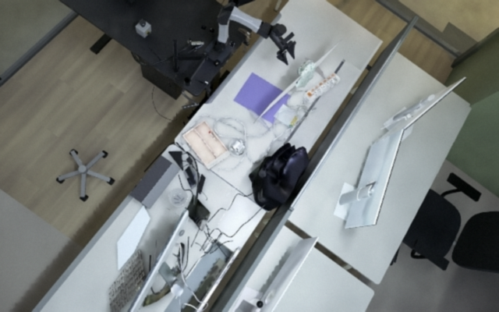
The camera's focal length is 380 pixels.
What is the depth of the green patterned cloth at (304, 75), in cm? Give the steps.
Physical size ≈ 17.5 cm
Edge pixels: (301, 87), (309, 60)
Size in the image = sqrt((309 - 301)^2 + (87 - 60)^2) = 28 px
Depth = focal length * physical size / size in the image = 380 * 17.5 / 28 = 237.5 cm
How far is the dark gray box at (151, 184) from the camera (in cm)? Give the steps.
Physical size ≈ 30.5 cm
Edge pixels: (139, 201), (170, 161)
Size in the image = sqrt((170 - 139)^2 + (201 - 161)^2) = 51 px
Depth = focal length * physical size / size in the image = 380 * 30.5 / 51 = 227.3 cm
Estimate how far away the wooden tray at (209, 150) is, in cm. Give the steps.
Physical size ≈ 28.8 cm
Edge pixels: (193, 127), (219, 162)
Size in the image = sqrt((219 - 193)^2 + (162 - 127)^2) = 44 px
Depth = focal length * physical size / size in the image = 380 * 28.8 / 44 = 248.7 cm
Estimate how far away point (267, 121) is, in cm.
258.1
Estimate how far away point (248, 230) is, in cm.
236.7
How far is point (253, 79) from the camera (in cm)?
264.0
